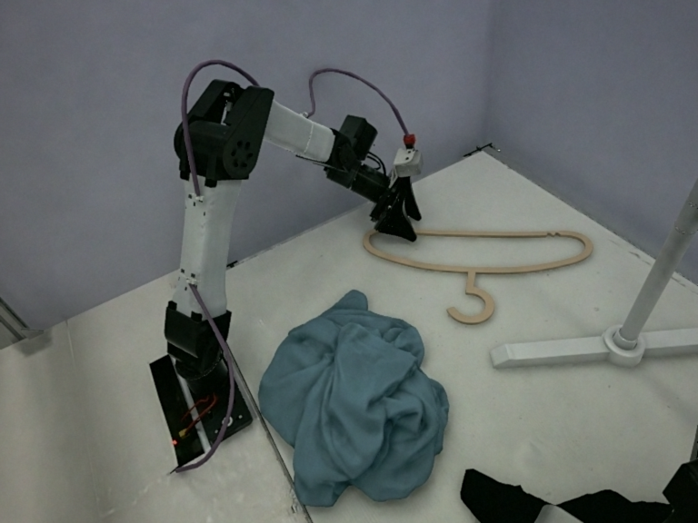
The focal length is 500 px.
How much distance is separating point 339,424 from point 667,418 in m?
0.440

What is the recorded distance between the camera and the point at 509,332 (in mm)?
795

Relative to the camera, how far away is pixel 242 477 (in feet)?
2.244

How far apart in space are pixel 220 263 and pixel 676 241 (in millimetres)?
561

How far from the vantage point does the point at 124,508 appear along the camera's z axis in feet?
2.216

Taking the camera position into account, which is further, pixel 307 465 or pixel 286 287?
pixel 286 287

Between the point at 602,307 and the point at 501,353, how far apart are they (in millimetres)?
201

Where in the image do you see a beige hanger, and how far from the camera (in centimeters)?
[470,284], 86.6 centimeters

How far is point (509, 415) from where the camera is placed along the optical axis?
0.697 m

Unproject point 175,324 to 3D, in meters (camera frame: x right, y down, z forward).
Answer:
(-0.242, 0.088, 0.696)

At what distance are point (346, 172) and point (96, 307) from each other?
0.548 meters

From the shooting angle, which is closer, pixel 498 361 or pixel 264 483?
pixel 264 483

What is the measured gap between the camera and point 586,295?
2.711ft

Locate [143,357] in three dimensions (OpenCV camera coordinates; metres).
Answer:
(-0.354, 0.165, 0.857)

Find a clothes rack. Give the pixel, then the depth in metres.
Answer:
(613, 345), 0.719 metres

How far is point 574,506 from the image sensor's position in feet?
1.835

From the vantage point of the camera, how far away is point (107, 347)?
0.883 m

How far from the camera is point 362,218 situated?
41.15 inches

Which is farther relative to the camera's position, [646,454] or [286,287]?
[286,287]
